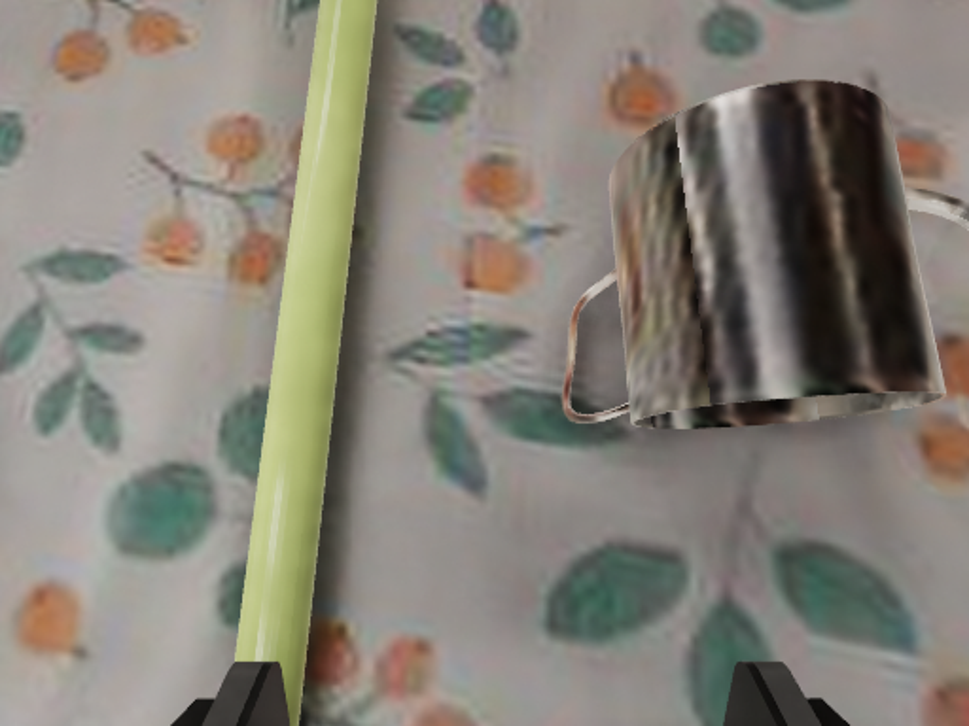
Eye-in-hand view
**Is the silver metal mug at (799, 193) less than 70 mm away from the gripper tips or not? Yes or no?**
No.

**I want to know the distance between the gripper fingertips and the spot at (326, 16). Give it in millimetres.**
205

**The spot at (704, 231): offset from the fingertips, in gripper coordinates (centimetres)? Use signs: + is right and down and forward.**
[4.7, -7.2, 5.9]

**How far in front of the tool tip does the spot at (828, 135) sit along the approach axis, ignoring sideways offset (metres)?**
0.062

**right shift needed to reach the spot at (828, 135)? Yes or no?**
Yes.

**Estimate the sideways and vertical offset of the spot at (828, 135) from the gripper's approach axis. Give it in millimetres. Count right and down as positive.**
[73, -93]

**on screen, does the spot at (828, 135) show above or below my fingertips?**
Above.

